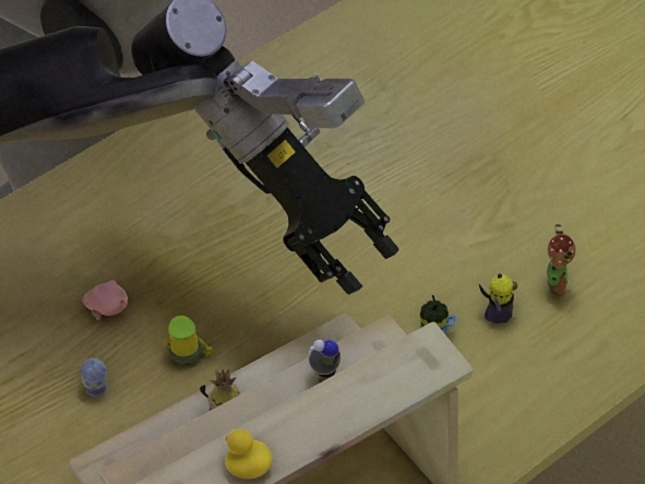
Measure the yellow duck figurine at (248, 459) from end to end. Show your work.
Actual span ≈ 3.6 cm
Opposite edges: (248, 432), (248, 478)
Span in the image = 478 - 432 = 46 px
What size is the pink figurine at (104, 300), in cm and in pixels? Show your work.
Actual span ≈ 3.8 cm
Opposite edges: (88, 309), (124, 291)
Span in the image = √((124 - 88)² + (309 - 291)²) = 40 px
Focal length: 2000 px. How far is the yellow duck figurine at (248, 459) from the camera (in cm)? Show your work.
Depth = focal length · actual span / span in the image = 2000 · 3.6 / 46 = 156.5 cm
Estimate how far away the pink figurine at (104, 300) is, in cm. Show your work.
Depth = focal length · actual span / span in the image = 2000 · 3.8 / 40 = 190.0 cm
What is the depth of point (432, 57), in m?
2.169
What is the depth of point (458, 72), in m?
2.153
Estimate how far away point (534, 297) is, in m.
1.945
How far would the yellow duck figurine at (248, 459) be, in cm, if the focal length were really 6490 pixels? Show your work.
Depth = focal length · actual span / span in the image = 6490 · 3.6 / 46 = 507.9 cm
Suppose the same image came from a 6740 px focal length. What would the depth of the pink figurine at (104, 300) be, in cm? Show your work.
Depth = focal length · actual span / span in the image = 6740 · 3.8 / 40 = 640.3 cm
